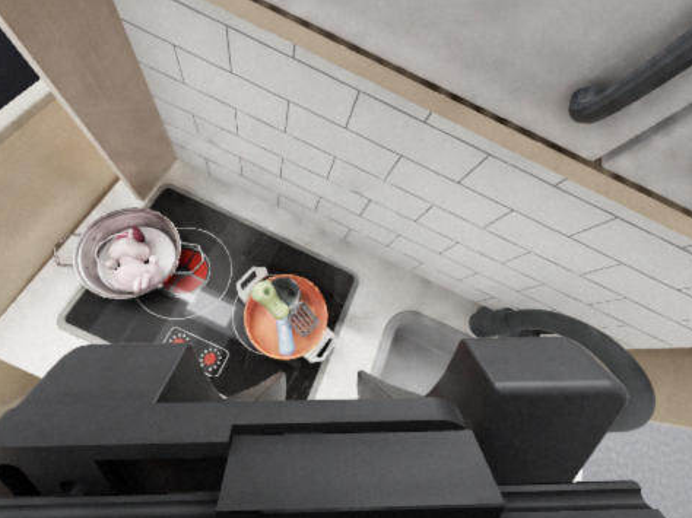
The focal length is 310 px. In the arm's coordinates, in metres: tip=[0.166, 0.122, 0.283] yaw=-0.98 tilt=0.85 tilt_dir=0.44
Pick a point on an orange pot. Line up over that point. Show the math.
Orange pot: pixel (254, 329)
Going straight down, the gripper lands at: (289, 367)
Error right in the picture ≈ -0.038 m
Error up in the picture ≈ 0.040 m
Picture right, in the arm's axes = (cos(yaw), sin(yaw)) = (cos(-0.98), sin(-0.98)) = (0.557, -0.830)
Picture up, in the arm's axes = (-sin(yaw), cos(yaw)) = (0.830, 0.557)
Move = error right * picture right + error up * picture up = -0.038 * (0.557, -0.830) + 0.040 * (0.830, 0.557) = (0.012, 0.054) m
New position = tip + move = (0.166, 0.122) + (0.012, 0.054) = (0.178, 0.176) m
Length of the move = sqrt(0.012^2 + 0.054^2) = 0.055 m
Lined up to begin with (within 0.02 m)? 0.055 >= 0.02, so no
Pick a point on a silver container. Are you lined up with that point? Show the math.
Silver container: pixel (85, 260)
Going straight down, the gripper lands at: (289, 367)
Error right in the picture ≈ -0.208 m
Error up in the picture ≈ 0.105 m
Picture right, in the arm's axes = (cos(yaw), sin(yaw)) = (cos(-0.98), sin(-0.98)) = (0.557, -0.830)
Picture up, in the arm's axes = (-sin(yaw), cos(yaw)) = (0.830, 0.557)
Move = error right * picture right + error up * picture up = -0.208 * (0.557, -0.830) + 0.105 * (0.830, 0.557) = (-0.029, 0.231) m
New position = tip + move = (0.166, 0.122) + (-0.029, 0.231) = (0.137, 0.353) m
Length of the move = sqrt((-0.029)^2 + 0.231^2) = 0.233 m
Lined up (within 0.02 m)? 0.233 >= 0.02, so no
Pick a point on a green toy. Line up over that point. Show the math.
Green toy: pixel (270, 296)
Going straight down, the gripper lands at: (289, 367)
Error right in the picture ≈ -0.024 m
Error up in the picture ≈ 0.065 m
Picture right, in the arm's axes = (cos(yaw), sin(yaw)) = (cos(-0.98), sin(-0.98)) = (0.557, -0.830)
Picture up, in the arm's axes = (-sin(yaw), cos(yaw)) = (0.830, 0.557)
Move = error right * picture right + error up * picture up = -0.024 * (0.557, -0.830) + 0.065 * (0.830, 0.557) = (0.041, 0.056) m
New position = tip + move = (0.166, 0.122) + (0.041, 0.056) = (0.207, 0.178) m
Length of the move = sqrt(0.041^2 + 0.056^2) = 0.069 m
Lined up to begin with (within 0.02 m)? 0.069 >= 0.02, so no
